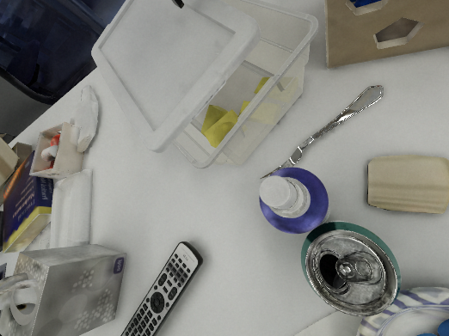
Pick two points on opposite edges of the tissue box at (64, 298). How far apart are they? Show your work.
Real span ≈ 15.4 cm
Edges: (42, 249), (81, 334)
Apparent span = √((81 − 42)² + (334 − 249)²) = 94 px
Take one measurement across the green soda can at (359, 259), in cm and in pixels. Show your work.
Real span ≈ 6.0 cm
Edges: (320, 298), (381, 238)
Apparent span = √((381 − 320)² + (298 − 238)²) = 86 px
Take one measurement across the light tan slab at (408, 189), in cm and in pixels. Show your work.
Real span ≈ 6.4 cm
Edges: (407, 212), (411, 154)
Apparent span = √((411 − 407)² + (212 − 154)²) = 58 px
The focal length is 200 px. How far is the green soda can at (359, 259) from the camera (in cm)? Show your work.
Distance from the camera = focal length × real span / apparent span = 200 × 6.0 / 86 = 14.0 cm
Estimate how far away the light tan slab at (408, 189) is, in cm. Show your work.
Distance from the camera = focal length × real span / apparent span = 200 × 6.4 / 58 = 22.1 cm
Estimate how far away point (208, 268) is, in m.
0.317
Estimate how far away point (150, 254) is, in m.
0.377
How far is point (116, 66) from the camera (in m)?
0.360
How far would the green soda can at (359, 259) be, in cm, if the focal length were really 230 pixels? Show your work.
Distance from the camera = focal length × real span / apparent span = 230 × 6.0 / 86 = 16.0 cm
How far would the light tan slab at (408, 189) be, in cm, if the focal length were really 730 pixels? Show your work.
Distance from the camera = focal length × real span / apparent span = 730 × 6.4 / 58 = 80.6 cm
